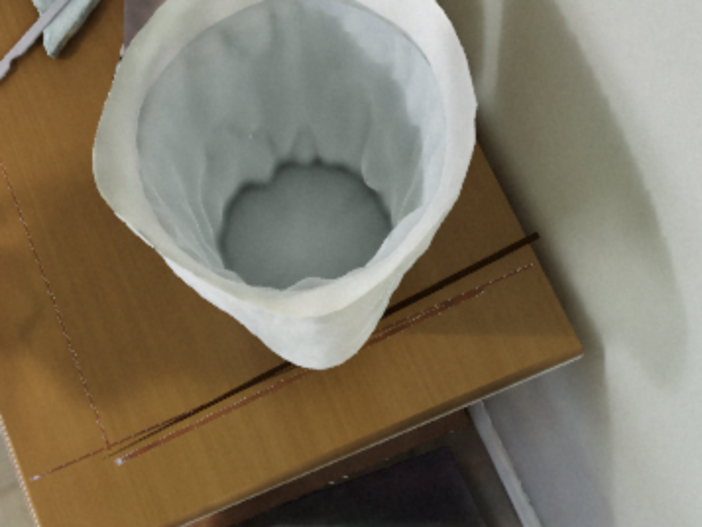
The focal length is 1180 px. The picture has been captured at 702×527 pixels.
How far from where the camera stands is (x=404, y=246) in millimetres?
740

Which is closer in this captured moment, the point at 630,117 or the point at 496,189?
the point at 630,117

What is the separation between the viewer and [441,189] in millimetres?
753

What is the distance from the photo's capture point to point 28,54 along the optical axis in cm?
109.6

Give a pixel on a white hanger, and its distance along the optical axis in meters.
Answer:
(46, 20), 1.094 meters

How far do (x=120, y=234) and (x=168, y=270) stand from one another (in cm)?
5.6

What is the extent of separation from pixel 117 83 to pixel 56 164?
358 mm

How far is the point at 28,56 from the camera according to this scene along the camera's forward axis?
1.095 metres

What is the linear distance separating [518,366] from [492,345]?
0.028 m

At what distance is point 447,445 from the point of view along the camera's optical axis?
6.170ft

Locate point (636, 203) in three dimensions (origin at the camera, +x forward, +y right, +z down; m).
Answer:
(0.821, 0.189, -0.040)

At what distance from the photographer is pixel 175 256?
72.1 centimetres

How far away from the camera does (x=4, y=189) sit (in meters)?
1.065

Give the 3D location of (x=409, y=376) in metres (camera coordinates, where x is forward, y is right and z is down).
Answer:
(1.028, 0.049, 0.097)

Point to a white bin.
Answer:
(335, 97)

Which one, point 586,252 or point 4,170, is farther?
point 4,170

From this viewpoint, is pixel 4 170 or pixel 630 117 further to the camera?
pixel 4 170

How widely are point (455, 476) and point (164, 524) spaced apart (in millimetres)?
927

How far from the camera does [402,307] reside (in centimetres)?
104.1
